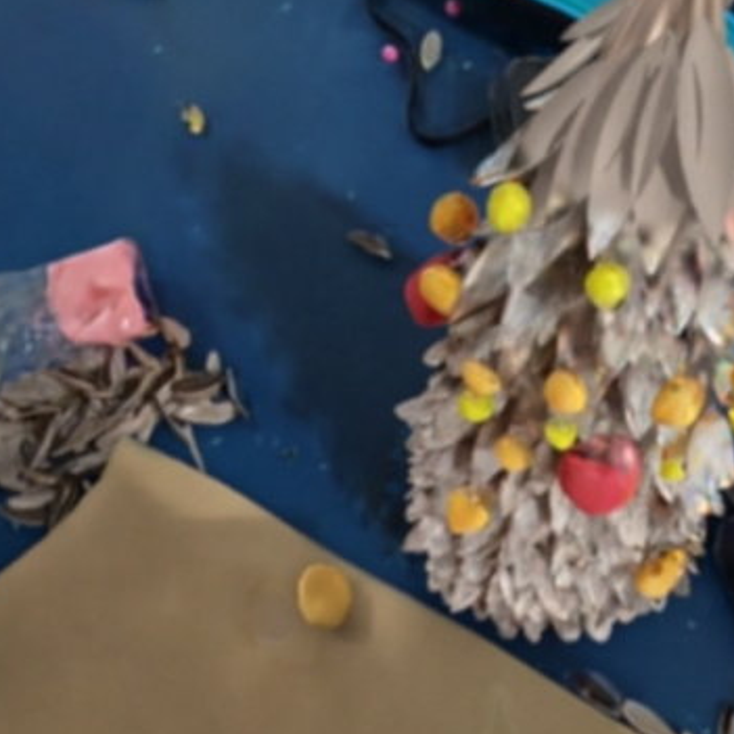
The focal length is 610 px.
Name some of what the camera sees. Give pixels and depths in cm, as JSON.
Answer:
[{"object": "clear bag", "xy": [80, 295], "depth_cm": 28.6}, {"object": "cone-shaped tree decoration", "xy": [657, 239], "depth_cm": 7.7}]

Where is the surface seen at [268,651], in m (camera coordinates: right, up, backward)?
(-0.035, -0.107, -0.224)

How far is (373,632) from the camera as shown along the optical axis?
0.719 ft

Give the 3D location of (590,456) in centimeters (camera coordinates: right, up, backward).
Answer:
(4.1, -1.7, -10.5)

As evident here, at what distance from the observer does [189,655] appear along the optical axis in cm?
22.9

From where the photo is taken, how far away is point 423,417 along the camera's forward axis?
0.157 meters

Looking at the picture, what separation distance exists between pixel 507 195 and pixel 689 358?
4.2 centimetres

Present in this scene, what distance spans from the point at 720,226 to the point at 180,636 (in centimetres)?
22.9

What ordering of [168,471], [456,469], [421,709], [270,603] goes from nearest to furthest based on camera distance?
[456,469]
[421,709]
[270,603]
[168,471]

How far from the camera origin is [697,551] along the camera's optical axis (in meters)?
0.173

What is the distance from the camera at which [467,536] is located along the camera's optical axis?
0.154 m

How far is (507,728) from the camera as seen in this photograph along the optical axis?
7.71 inches

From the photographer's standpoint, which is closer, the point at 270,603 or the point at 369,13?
the point at 270,603

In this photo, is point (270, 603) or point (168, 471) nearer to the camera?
point (270, 603)

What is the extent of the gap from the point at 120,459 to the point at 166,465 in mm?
19

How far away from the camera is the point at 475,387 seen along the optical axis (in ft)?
0.336

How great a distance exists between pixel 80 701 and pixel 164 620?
0.129ft

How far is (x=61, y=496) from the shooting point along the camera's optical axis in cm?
26.3
